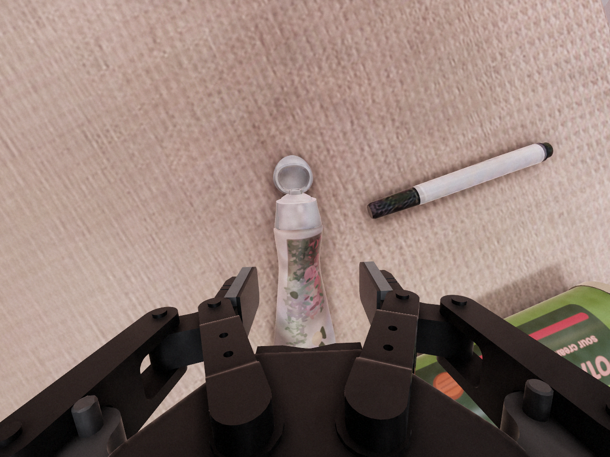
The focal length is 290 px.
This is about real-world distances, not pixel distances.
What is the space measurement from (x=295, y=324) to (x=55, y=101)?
23.8cm

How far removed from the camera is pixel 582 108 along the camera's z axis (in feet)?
0.76

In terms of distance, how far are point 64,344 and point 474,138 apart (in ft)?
1.21

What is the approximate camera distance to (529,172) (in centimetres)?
23.6

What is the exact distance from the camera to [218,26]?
8.29 inches

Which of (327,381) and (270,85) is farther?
(270,85)

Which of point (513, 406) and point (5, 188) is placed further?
point (5, 188)

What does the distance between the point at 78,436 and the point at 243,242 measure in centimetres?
16.9

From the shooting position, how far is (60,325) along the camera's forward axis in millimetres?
234

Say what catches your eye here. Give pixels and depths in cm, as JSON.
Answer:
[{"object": "toothpaste tube", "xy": [300, 317], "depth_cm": 20.6}, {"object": "white marker pen", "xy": [494, 170], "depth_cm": 21.8}]

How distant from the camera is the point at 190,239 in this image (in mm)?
230

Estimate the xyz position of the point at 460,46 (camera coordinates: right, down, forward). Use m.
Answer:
(0.118, -0.138, 0.220)

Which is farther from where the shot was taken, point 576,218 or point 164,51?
point 576,218

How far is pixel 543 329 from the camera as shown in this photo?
0.20 metres

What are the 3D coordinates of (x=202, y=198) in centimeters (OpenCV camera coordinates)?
(-7.9, -2.3, 22.6)

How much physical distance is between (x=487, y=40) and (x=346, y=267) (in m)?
0.20

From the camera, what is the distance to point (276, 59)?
0.707ft

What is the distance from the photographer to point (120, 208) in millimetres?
224
